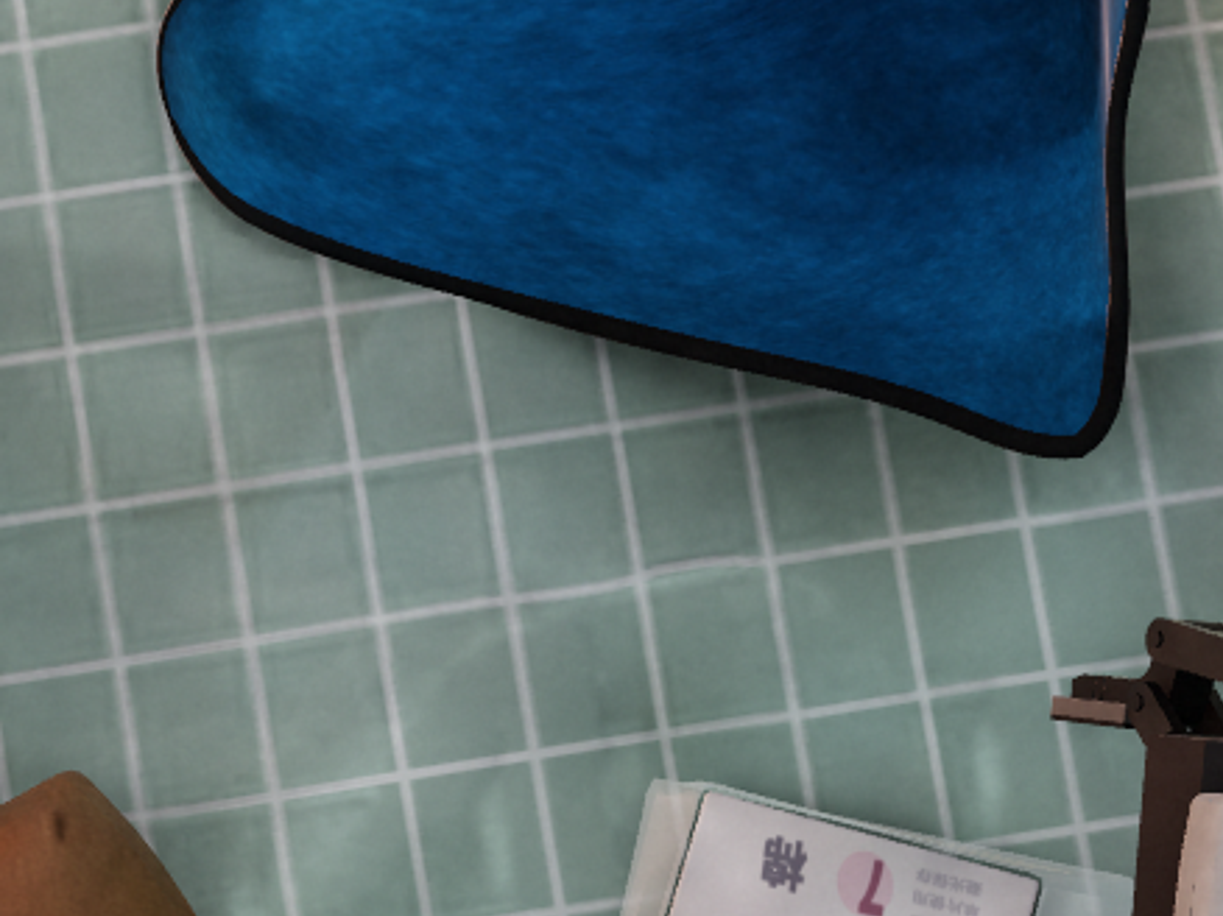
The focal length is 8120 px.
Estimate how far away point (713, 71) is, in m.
2.405
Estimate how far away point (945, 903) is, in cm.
235.4
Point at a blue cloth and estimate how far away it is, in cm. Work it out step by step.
Pixel: (797, 152)
Edge pixels: (182, 150), (1125, 150)
Apparent size = 1125 − 182 = 943 px
Real size ≈ 27.9 cm
Distance = focal length × real size / apparent size = 8120 × 27.9 / 943 = 240.2 cm
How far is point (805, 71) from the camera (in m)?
2.416
